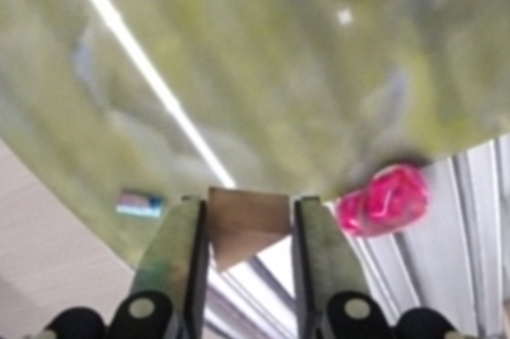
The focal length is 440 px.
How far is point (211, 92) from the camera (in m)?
0.17
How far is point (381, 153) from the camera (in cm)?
19.0
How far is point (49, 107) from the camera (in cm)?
17.1
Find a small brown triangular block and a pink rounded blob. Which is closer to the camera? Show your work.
Small brown triangular block: pixel (240, 214), depth: about 10.6 cm
Pink rounded blob: pixel (367, 214), depth: about 18.8 cm
Compare the depths: 10.6 < 18.8
Closer to the camera: small brown triangular block
